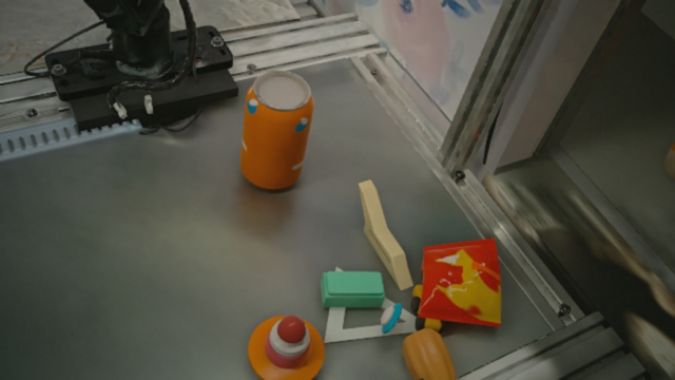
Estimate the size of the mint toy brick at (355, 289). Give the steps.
True size ≈ 5.8 cm
Opposite edges: (320, 289), (383, 289)
Apparent size = 383 − 320 = 63 px
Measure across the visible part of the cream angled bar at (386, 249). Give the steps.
True size ≈ 11.2 cm
Opposite edges: (358, 184), (404, 289)
Apparent size = √((404 − 358)² + (289 − 184)²) = 115 px
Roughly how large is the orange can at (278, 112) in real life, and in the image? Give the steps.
True size ≈ 12.1 cm
Opposite edges: (272, 188), (282, 70)
Apparent size = √((282 − 272)² + (188 − 70)²) = 118 px
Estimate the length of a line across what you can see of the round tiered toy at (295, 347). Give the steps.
True size ≈ 6.5 cm
Opposite edges: (247, 347), (323, 347)
Apparent size = 323 − 247 = 76 px
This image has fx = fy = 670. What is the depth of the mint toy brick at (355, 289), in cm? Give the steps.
Distance from the camera = focal length × true size / apparent size = 670 × 5.8 / 63 = 61.7 cm
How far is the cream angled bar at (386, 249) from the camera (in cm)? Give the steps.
Distance from the camera = focal length × true size / apparent size = 670 × 11.2 / 115 = 65.3 cm
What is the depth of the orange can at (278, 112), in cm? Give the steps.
Distance from the camera = focal length × true size / apparent size = 670 × 12.1 / 118 = 68.7 cm
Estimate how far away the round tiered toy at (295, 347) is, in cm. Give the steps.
Distance from the camera = focal length × true size / apparent size = 670 × 6.5 / 76 = 57.3 cm
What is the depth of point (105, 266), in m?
0.615
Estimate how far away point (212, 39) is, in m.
0.807
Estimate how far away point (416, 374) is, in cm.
57.7
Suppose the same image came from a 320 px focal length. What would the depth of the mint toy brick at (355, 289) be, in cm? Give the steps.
Distance from the camera = focal length × true size / apparent size = 320 × 5.8 / 63 = 29.5 cm
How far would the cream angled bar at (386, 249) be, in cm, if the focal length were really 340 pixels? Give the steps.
Distance from the camera = focal length × true size / apparent size = 340 × 11.2 / 115 = 33.1 cm
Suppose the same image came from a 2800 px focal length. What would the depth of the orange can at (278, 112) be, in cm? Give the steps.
Distance from the camera = focal length × true size / apparent size = 2800 × 12.1 / 118 = 287.1 cm
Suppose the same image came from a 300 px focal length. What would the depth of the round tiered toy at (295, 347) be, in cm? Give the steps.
Distance from the camera = focal length × true size / apparent size = 300 × 6.5 / 76 = 25.7 cm
